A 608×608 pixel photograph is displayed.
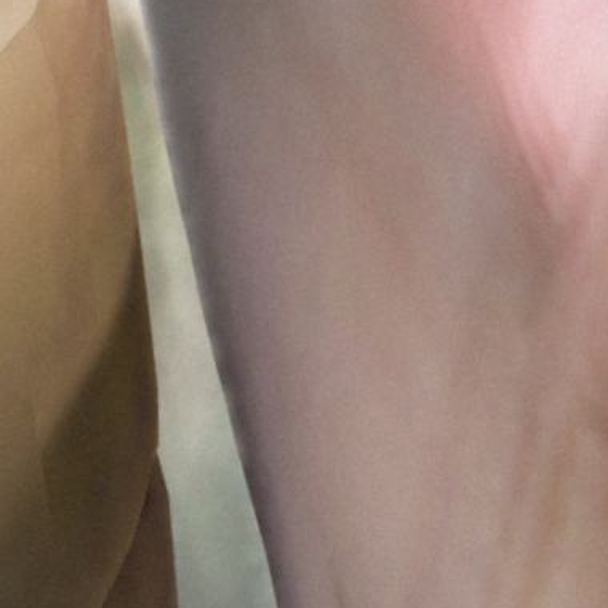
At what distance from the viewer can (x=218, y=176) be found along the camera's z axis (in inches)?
10.41

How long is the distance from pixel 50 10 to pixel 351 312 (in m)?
0.06

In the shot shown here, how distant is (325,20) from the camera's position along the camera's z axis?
0.724 ft

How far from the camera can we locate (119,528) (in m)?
0.22

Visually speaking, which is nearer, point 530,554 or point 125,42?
point 530,554

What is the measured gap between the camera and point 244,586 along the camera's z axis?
358 millimetres

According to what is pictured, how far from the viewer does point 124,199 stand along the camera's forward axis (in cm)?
20.5

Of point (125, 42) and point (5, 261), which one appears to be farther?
point (125, 42)

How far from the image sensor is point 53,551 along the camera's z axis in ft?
0.69

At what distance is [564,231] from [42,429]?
41 mm

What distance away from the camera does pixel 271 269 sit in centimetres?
25.1

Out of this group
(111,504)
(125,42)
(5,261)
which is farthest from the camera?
(125,42)

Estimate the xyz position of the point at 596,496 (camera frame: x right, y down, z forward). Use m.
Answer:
(0.018, 0.012, 0.193)

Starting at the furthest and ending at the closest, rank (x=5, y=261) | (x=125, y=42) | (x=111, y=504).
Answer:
(x=125, y=42)
(x=111, y=504)
(x=5, y=261)

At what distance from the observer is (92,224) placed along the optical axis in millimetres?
197

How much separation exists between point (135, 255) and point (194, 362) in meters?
0.17

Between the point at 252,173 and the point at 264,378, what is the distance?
0.02 meters

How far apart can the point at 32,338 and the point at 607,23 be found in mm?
45

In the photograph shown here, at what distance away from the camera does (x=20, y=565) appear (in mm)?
207

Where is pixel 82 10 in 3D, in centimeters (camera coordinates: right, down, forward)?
(-1.3, -1.7, 18.3)

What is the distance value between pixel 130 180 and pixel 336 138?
0.074 ft

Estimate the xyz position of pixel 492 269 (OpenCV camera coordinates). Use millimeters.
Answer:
(12, -2, 194)
